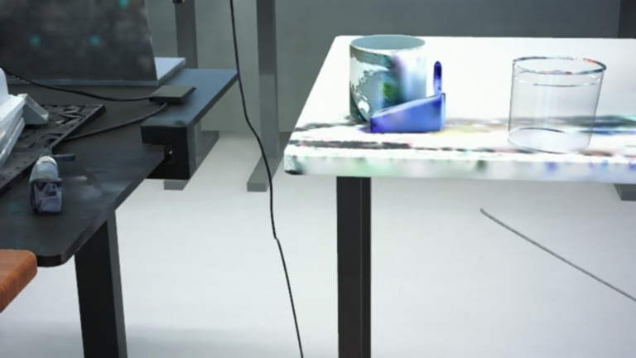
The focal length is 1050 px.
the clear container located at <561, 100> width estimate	11 centimetres.
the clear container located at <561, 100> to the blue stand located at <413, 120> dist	20 centimetres.
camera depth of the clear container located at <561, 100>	130 centimetres.
